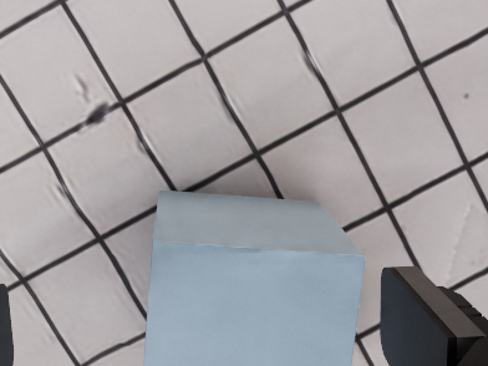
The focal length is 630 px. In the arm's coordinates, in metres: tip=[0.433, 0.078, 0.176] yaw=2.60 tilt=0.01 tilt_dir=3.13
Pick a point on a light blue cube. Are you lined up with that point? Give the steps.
Light blue cube: at (272, 341)
Going straight down, the gripper lands at: (189, 186)
Error right in the image ≈ 0.025 m
Error up in the image ≈ -0.036 m
Image right, in the arm's axes = (cos(yaw), sin(yaw)) = (cos(2.60), sin(2.60)) = (-0.857, 0.516)
Image up, in the arm's axes = (-sin(yaw), cos(yaw)) = (-0.516, -0.857)
Move = error right × image right + error up × image up = 0.025 × (-0.857, 0.516) + (-0.036) × (-0.516, -0.857) = (-0.003, 0.044) m
Target = tip + move = (0.433, 0.078) + (-0.003, 0.044) = (0.430, 0.122) m
Length of the move = √((-0.003)² + 0.044²) = 0.044 m
Lined up (within 0.02 m)? 0.044 ≥ 0.02, so no
